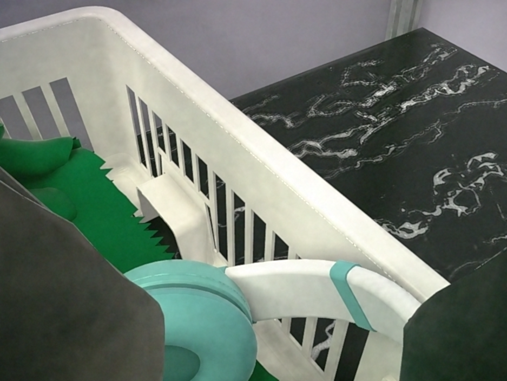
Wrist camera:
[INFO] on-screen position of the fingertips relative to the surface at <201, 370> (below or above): above
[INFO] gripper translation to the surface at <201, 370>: 1.3 inches left, 3.8 inches down and 4.5 inches forward
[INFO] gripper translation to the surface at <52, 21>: 6.3 inches left, 2.1 inches up and 12.1 inches forward
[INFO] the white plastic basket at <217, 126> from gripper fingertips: 8.2 inches
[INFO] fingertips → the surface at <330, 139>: 16.9 inches
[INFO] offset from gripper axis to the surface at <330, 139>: 2.0 inches right and 2.0 inches down
